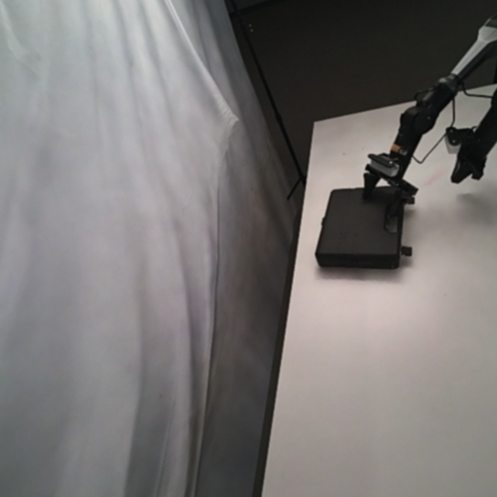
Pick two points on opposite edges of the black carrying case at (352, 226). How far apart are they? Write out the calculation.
Actual size ≈ 21.5 cm
Opposite edges: (321, 225), (402, 228)
Size in the image = √((402 − 321)² + (228 − 225)²) = 81 px
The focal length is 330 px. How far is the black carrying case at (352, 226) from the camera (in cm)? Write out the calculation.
Distance from the camera = focal length × actual size / size in the image = 330 × 21.5 / 81 = 87.6 cm
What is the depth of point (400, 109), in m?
1.289
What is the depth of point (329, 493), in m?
0.584
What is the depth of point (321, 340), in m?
0.774
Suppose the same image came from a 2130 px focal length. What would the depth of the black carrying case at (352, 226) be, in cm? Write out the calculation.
Distance from the camera = focal length × actual size / size in the image = 2130 × 21.5 / 81 = 565.4 cm
